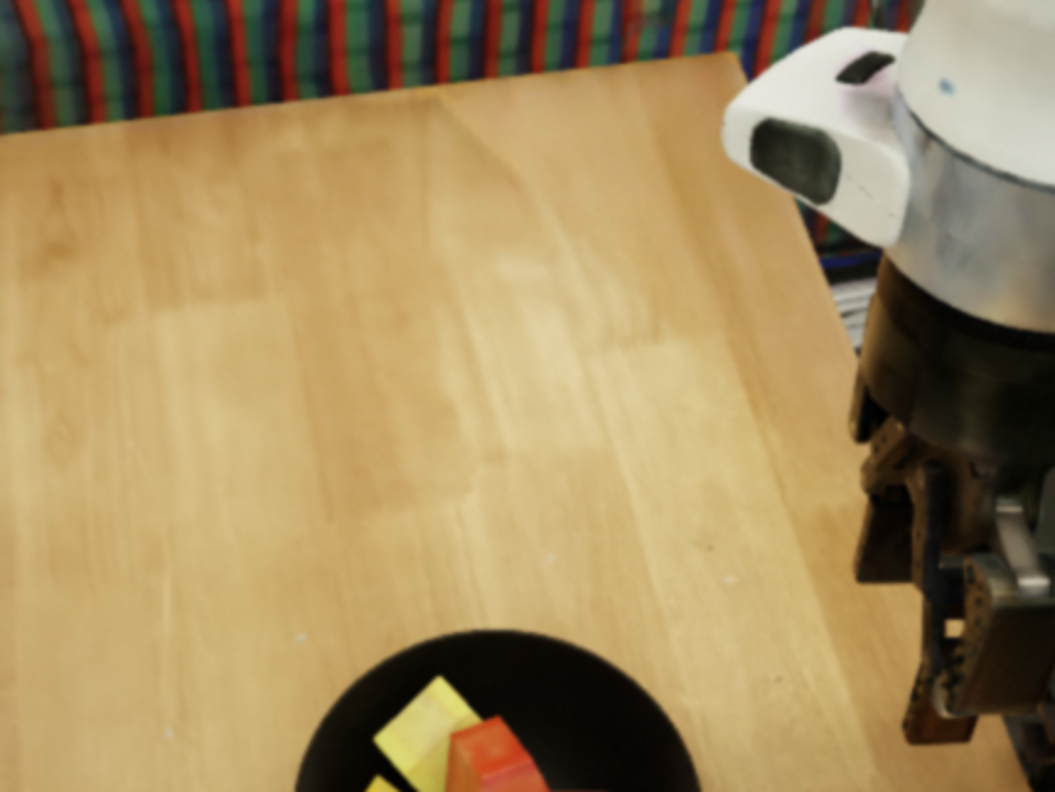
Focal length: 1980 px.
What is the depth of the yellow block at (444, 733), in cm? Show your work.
Physical size ≈ 4.0 cm
Endpoints: (403, 775), (470, 708)
Size in pixels = √((470 − 403)² + (775 − 708)²) = 95 px
Depth = focal length × physical size / size in pixels = 1980 × 4.0 / 95 = 83.4 cm
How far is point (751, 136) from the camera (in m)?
0.577
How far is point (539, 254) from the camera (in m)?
1.121
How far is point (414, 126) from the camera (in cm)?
118.6
